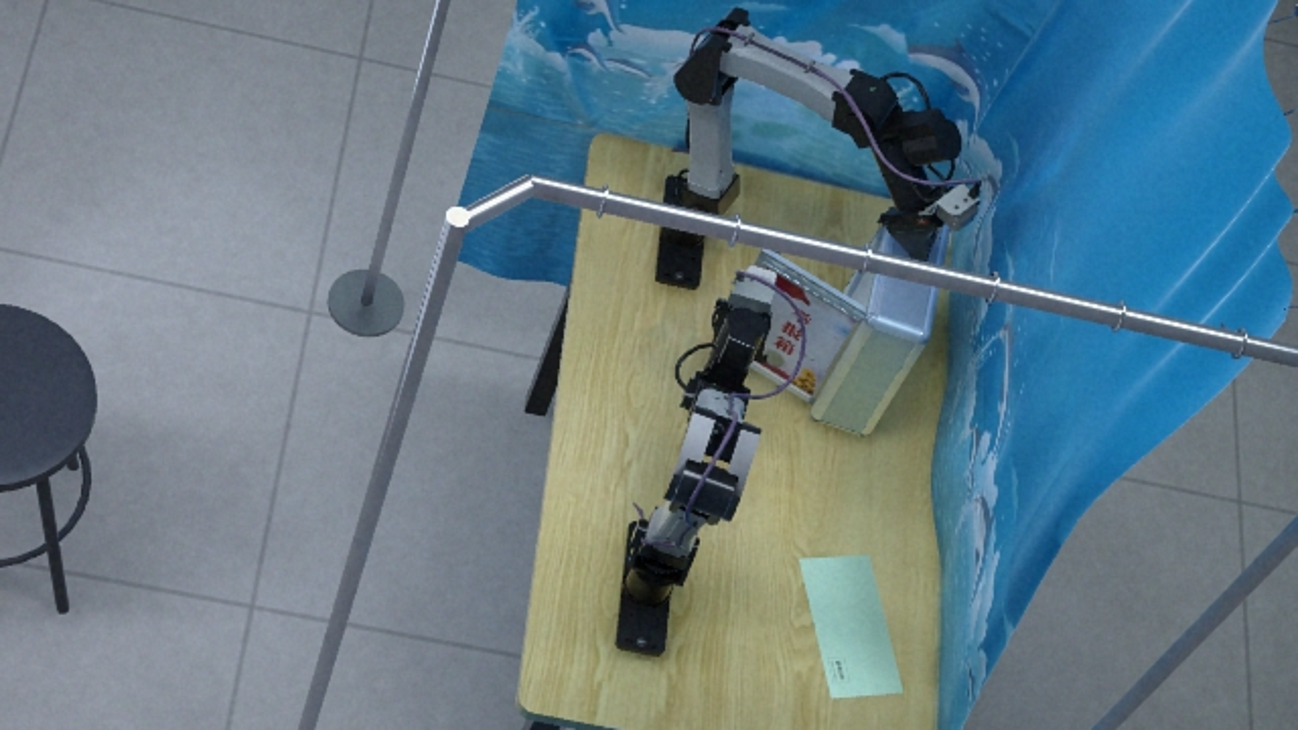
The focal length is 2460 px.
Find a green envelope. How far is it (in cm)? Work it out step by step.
Location: (848, 651)
Edge pixels: (834, 557), (867, 695)
Size in pixels = √((867 - 834)² + (695 - 557)²) = 142 px
Actual size ≈ 21.3 cm
Depth = focal length × actual size / size in pixels = 2460 × 21.3 / 142 = 369.0 cm
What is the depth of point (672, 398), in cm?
363.5
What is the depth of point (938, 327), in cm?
381.9
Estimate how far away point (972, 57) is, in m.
3.633
